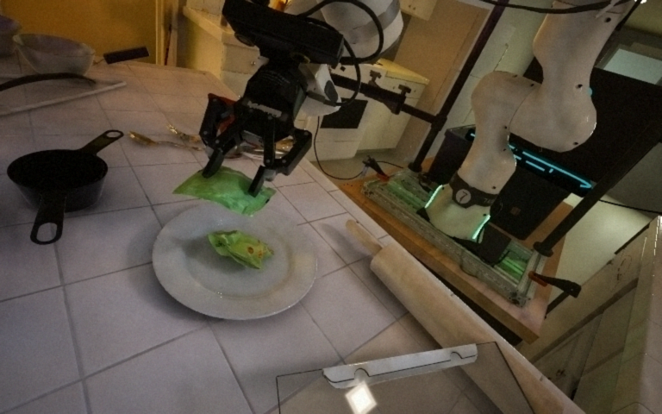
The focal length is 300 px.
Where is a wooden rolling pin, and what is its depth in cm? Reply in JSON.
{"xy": [404, 284], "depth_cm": 43.0}
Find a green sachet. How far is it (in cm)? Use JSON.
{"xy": [236, 184], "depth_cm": 35.9}
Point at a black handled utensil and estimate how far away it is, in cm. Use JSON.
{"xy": [110, 57], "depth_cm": 79.9}
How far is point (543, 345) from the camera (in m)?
1.229
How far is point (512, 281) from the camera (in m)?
0.722
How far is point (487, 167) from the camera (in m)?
0.695
